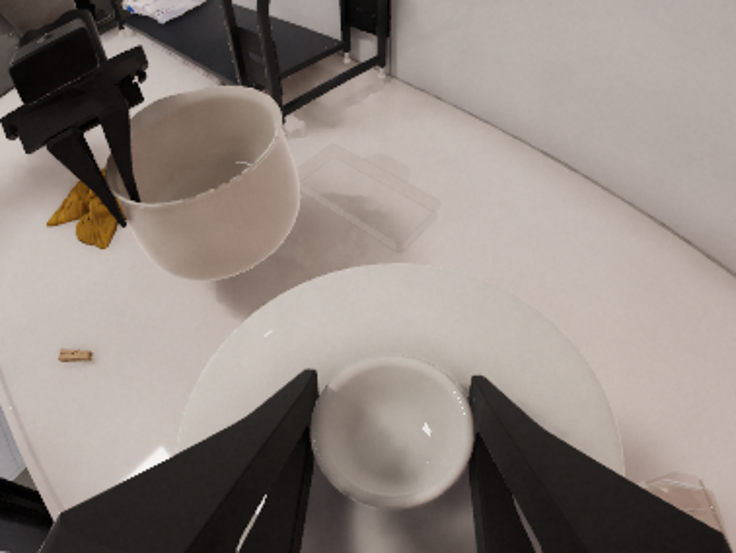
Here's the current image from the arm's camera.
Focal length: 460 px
forward distance from the fingertips along the tool axis to the white round pot at (193, 180) (mm) = 269
the white round pot at (193, 180) horizontal offset from tool tip (mm; use signs: + is left) = 177
